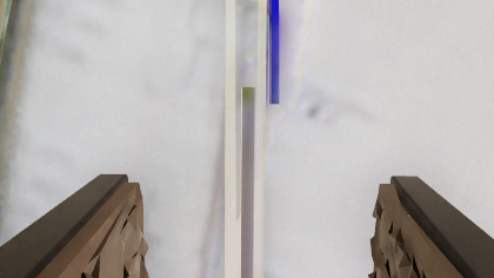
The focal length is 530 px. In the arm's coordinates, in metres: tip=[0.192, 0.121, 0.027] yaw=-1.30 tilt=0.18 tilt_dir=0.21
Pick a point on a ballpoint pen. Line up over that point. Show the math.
Ballpoint pen: pixel (252, 222)
Spot straight below the gripper: (260, 227)
Offset right in the picture ≈ -0.002 m
Offset up in the picture ≈ 0.001 m
Picture right, in the arm's axes = (cos(yaw), sin(yaw)) = (cos(-1.30), sin(-1.30)) = (0.267, -0.964)
Picture up, in the arm's axes = (-sin(yaw), cos(yaw)) = (0.964, 0.267)
Move = offset right * picture right + offset up * picture up = -0.002 * (0.267, -0.964) + 0.001 * (0.964, 0.267) = (0.000, 0.002) m
Target = tip + move = (0.192, 0.121) + (0.000, 0.002) = (0.192, 0.123) m
Distance to move = sqrt(0.000^2 + 0.002^2) = 0.002 m
Already lined up (within 0.02 m)? 0.002 < 0.02, so yes
